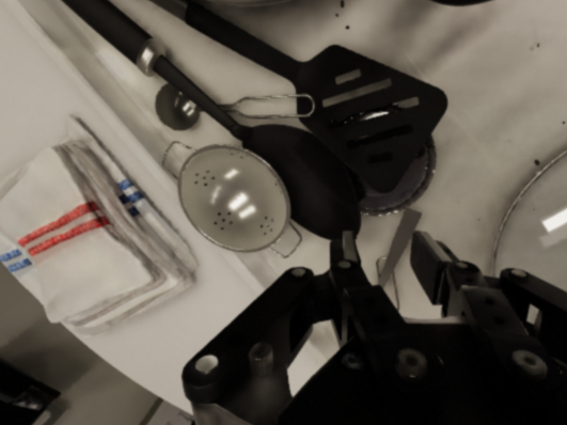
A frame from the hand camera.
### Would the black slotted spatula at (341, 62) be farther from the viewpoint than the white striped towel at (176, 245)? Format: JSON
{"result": false}

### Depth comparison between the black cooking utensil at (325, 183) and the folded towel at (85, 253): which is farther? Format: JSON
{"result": "folded towel"}

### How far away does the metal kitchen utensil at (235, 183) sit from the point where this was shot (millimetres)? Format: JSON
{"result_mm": 299}

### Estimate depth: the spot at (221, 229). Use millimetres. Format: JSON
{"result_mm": 299}

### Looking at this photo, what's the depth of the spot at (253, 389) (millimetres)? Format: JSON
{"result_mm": 79}

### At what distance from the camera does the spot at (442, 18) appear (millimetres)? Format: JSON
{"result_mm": 201}

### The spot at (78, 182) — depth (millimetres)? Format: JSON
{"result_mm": 299}

